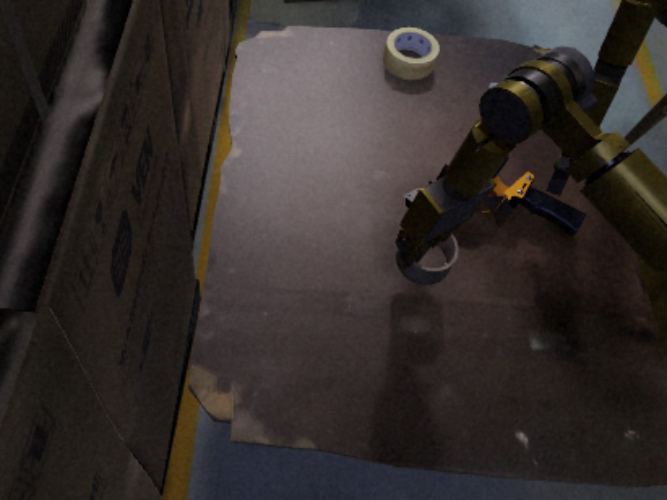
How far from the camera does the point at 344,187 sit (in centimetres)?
113.5

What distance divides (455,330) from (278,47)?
694 mm

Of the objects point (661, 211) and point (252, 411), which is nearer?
point (661, 211)

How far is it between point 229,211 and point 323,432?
40.4cm

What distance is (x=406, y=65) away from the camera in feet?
4.123

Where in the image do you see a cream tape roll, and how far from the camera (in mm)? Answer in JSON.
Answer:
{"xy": [414, 39], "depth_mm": 1310}

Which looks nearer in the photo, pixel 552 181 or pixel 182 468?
pixel 552 181

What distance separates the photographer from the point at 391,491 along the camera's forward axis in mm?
1606

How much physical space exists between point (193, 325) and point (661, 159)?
171.7 cm

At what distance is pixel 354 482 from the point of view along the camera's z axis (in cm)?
160.1

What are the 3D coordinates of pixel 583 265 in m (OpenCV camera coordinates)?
(0.425, 0.023, 1.122)

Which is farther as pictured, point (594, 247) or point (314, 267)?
point (594, 247)

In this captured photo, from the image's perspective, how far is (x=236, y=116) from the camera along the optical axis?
1.184 metres

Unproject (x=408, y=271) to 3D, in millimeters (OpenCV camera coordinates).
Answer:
(111, 31, 975)

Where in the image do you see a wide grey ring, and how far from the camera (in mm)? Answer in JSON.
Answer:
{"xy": [451, 252], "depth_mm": 986}

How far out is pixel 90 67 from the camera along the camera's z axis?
0.654 metres

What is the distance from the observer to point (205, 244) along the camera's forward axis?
6.117ft

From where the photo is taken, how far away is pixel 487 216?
114.6 cm

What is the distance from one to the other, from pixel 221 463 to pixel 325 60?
1.016m
